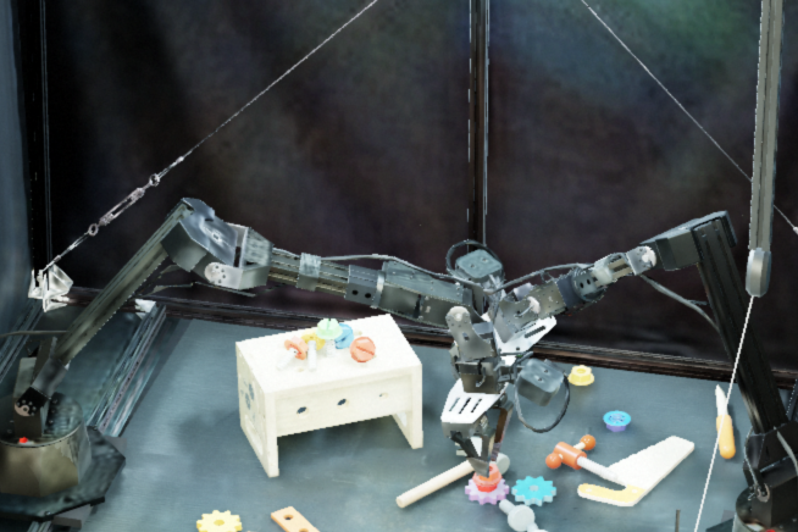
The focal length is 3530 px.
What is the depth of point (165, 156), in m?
4.639
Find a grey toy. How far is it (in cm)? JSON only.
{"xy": [521, 516], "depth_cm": 430.7}
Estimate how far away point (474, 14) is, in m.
4.398
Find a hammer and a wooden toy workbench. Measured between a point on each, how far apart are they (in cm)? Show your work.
Hammer: pixel (456, 472), depth ≈ 439.8 cm
Wooden toy workbench: pixel (276, 404), depth ≈ 437.0 cm
Difference across the image ≈ 24.0 cm
Depth difference = 439.8 − 437.0 = 2.8 cm
Straight-line distance = √(difference across the image² + depth difference²) = √(24.0² + 2.8²) = 24.2 cm
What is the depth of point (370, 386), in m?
4.404
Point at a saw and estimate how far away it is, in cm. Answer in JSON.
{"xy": [643, 471], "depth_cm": 441.8}
